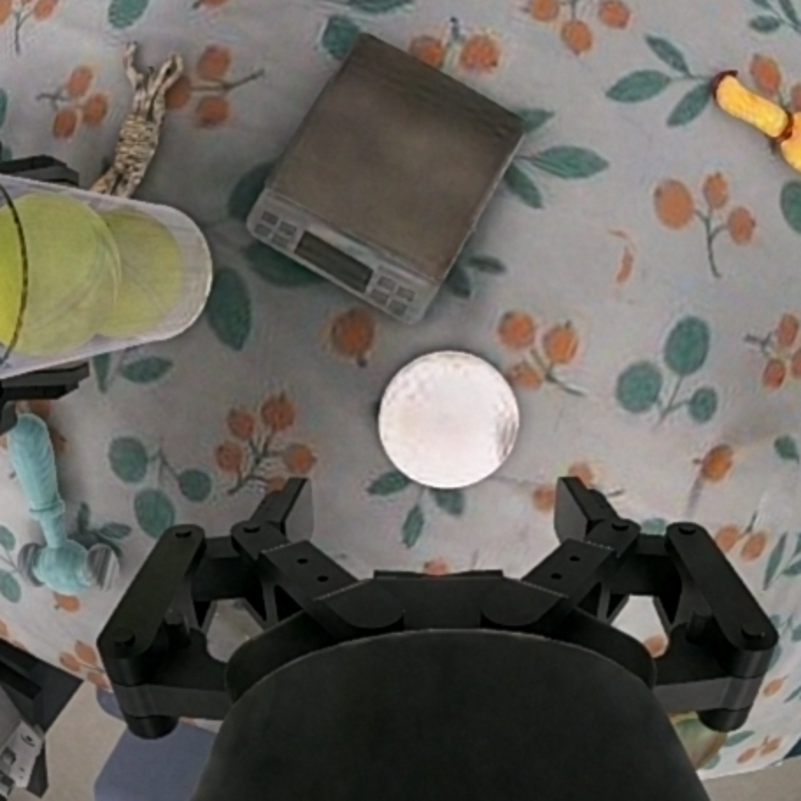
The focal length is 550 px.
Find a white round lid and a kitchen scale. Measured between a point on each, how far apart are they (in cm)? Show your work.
White round lid: pixel (465, 412), depth: about 29.1 cm
Kitchen scale: pixel (349, 195), depth: about 26.9 cm
Difference in the image plane: about 12.7 cm
Depth difference = 29.1 - 26.9 = 2.2 cm
Straight-line distance = sqrt(difference in the image plane^2 + depth difference^2) = sqrt(12.7^2 + 2.2^2) = 12.9 cm
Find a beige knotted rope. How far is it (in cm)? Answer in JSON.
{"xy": [127, 151], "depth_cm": 26.8}
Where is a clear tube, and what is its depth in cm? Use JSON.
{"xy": [88, 279], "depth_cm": 17.0}
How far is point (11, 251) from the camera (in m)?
0.154
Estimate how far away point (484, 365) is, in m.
0.289
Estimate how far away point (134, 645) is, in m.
0.082
